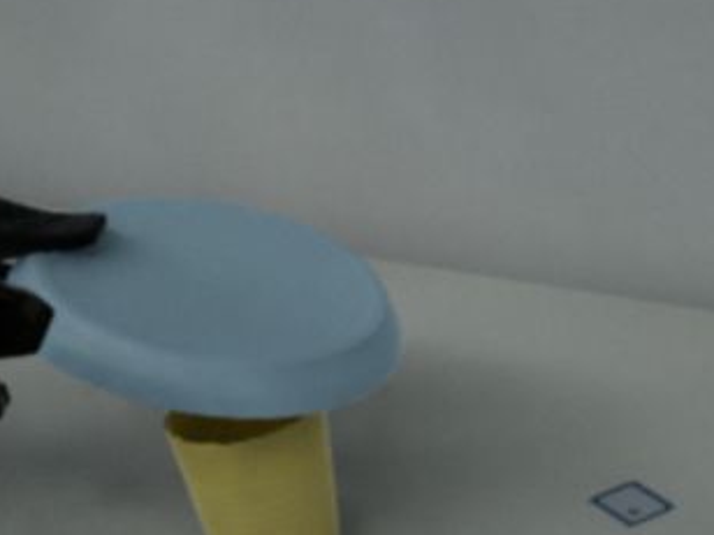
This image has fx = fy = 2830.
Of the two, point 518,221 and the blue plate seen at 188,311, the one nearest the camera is the blue plate seen at 188,311.
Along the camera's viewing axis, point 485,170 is 5.1 ft out.
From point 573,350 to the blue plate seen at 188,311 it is 1.0 ft.
